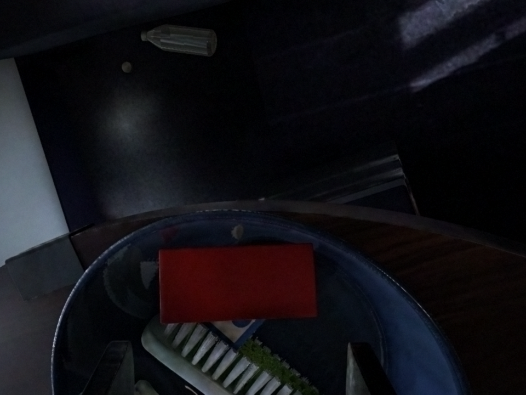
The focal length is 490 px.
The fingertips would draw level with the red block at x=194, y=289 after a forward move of 1.0 inches.
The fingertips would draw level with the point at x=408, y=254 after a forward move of 2.7 inches.
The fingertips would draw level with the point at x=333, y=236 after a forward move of 0.5 inches.
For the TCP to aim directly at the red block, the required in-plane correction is 0.7 inches to the left and 0.5 inches up.
